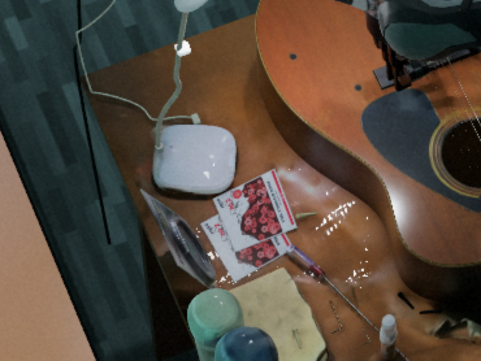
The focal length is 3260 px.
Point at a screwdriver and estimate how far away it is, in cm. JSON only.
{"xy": [298, 255], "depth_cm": 426.8}
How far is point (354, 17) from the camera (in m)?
4.328
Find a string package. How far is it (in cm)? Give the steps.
Location: (245, 226)
Endpoints: (223, 223), (285, 198)
Span in pixels = √((285 - 223)² + (223 - 198)²) = 67 px
Actual span ≈ 9.0 cm
Depth = focal length · actual span / span in pixels = 3260 · 9.0 / 67 = 437.9 cm
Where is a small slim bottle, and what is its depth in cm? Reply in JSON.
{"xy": [390, 325], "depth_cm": 412.1}
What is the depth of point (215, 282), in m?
4.245
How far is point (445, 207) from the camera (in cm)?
419.1
